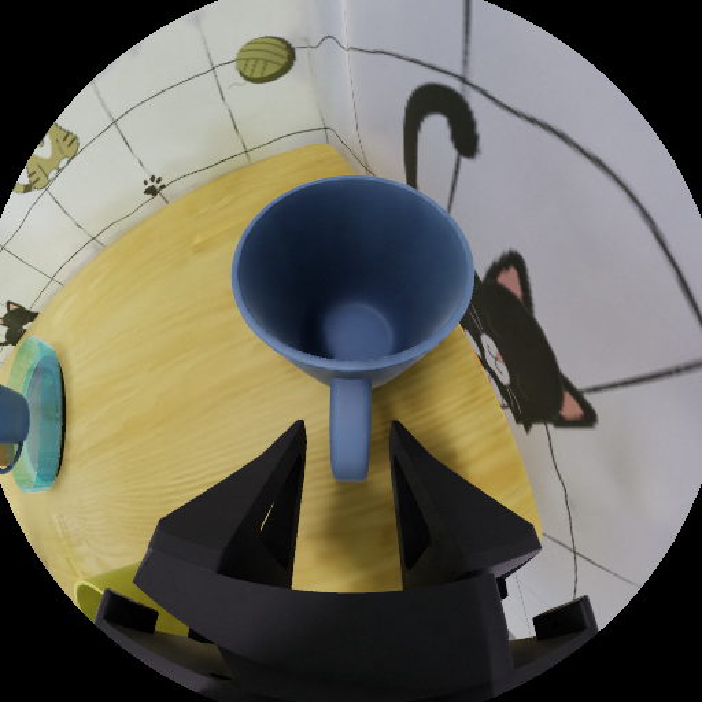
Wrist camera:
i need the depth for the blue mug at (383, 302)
17.7 cm
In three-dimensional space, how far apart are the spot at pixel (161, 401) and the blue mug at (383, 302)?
19.3 cm
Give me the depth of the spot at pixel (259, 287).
10.3 cm
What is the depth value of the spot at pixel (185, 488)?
14.9 cm
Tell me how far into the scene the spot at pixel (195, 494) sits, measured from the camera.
14.8 cm
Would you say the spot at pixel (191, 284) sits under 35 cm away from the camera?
yes
